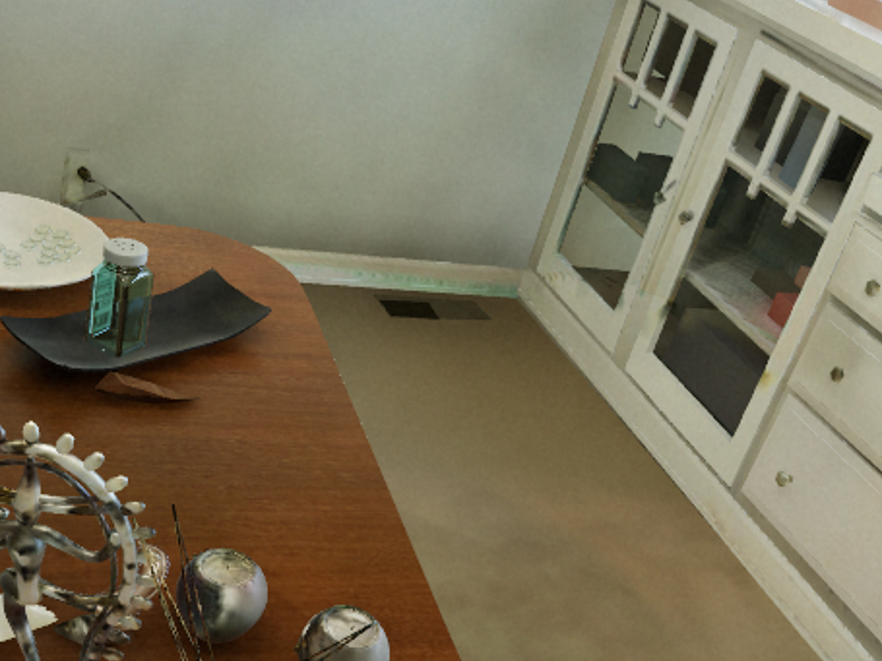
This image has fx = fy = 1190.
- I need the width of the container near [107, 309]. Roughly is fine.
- approximately 6 centimetres
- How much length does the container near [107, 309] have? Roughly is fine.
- approximately 9 centimetres
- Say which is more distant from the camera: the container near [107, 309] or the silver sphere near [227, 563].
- the container
